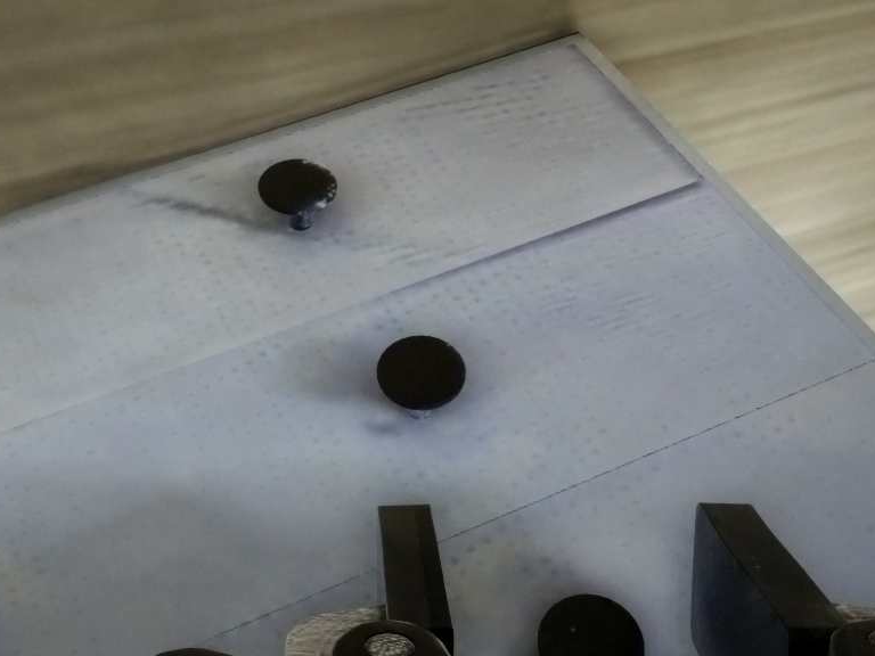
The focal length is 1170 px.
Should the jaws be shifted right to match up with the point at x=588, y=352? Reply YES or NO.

YES

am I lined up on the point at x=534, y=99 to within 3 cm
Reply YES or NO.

NO

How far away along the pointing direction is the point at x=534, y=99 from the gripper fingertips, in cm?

Looks like 11.1 cm.

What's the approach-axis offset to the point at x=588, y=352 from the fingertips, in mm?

52 mm along the approach axis.

